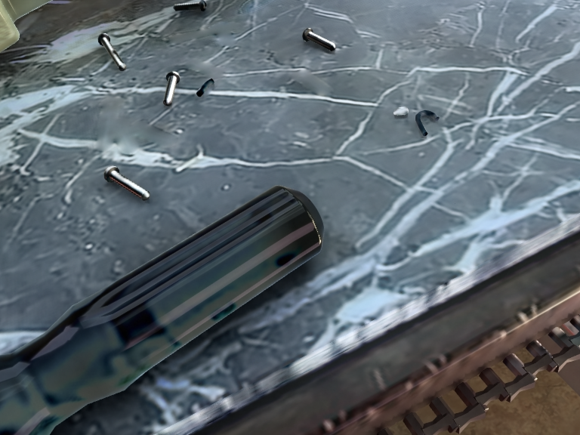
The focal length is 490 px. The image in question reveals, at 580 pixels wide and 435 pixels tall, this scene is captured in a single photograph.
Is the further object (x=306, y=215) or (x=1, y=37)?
(x=1, y=37)

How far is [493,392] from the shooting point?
0.409 ft

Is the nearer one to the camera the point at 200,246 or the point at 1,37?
the point at 200,246

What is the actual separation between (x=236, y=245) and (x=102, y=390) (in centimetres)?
3.8

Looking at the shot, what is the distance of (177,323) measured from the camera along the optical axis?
0.318 ft

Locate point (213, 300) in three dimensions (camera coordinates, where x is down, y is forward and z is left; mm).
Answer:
(17, 100, 16)

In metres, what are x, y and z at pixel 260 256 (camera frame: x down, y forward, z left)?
(0.008, 0.104, 0.006)

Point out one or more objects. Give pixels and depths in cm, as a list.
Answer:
- dark brown chain (569, 351): 13.1 cm
- black handled screwdriver (273, 232): 10.5 cm

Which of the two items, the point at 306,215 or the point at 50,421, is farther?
the point at 306,215

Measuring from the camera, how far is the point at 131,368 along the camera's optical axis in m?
0.093

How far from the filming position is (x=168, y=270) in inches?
3.91

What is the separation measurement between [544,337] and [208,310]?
57.0cm

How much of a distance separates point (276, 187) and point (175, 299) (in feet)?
0.115

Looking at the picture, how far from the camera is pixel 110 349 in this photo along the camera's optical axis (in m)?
0.090

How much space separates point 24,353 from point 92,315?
1.4cm

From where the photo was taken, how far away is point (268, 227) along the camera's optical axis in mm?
105

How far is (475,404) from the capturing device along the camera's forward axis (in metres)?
0.123

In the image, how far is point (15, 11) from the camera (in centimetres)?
19.3
